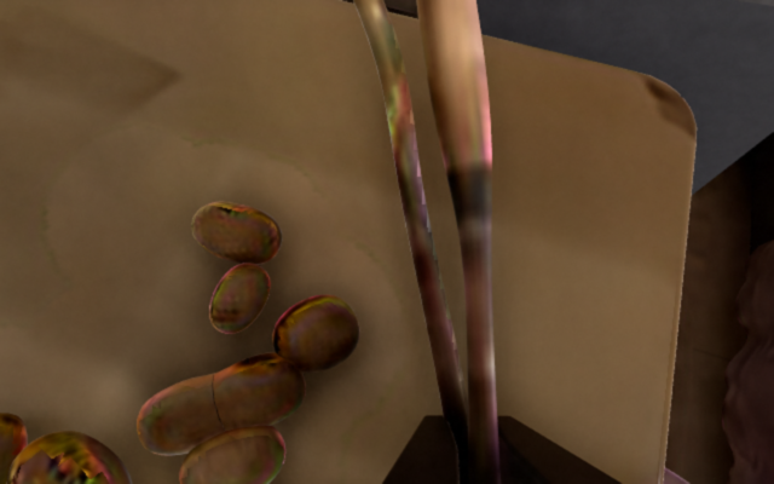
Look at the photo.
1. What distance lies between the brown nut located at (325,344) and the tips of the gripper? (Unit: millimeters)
32 millimeters
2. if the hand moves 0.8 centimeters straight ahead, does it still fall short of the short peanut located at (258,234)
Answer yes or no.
yes
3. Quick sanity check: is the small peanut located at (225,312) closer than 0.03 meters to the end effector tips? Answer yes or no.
no
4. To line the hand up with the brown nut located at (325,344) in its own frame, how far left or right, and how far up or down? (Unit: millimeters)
left 26 millimeters, up 17 millimeters
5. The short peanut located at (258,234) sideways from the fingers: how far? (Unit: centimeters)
left 4.2 centimeters
